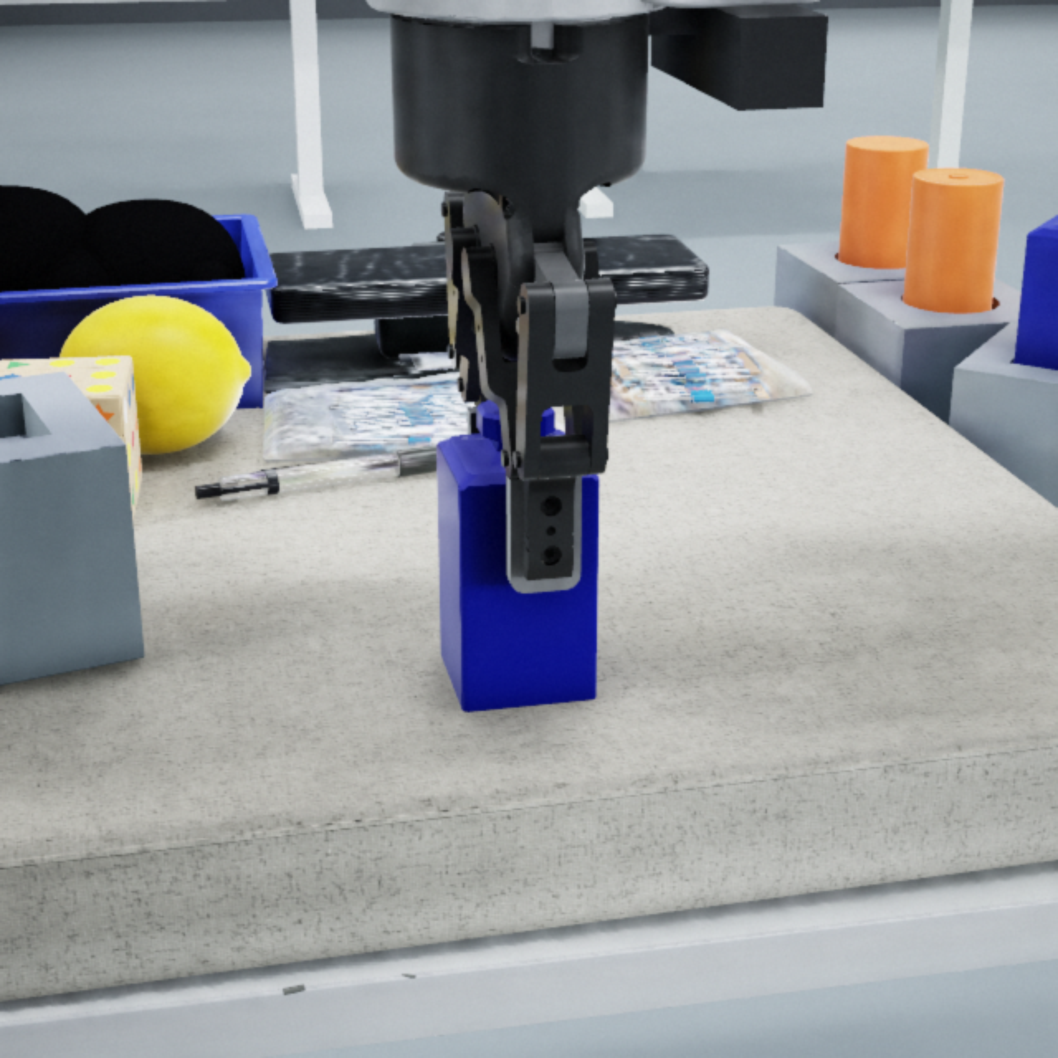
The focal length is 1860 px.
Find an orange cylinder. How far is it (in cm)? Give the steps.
Position in the image: (964, 200)
Edge pixels: (947, 312), (959, 168)
Apparent size = √((959 - 947)² + (312 - 168)²) = 144 px
Real size ≈ 7.5 cm
Distance = focal length · real size / apparent size = 1860 · 7.5 / 144 = 96.9 cm
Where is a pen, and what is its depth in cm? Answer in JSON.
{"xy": [379, 468], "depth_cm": 78.8}
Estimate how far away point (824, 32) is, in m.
0.514
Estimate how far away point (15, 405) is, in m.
0.655
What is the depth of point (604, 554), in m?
0.718
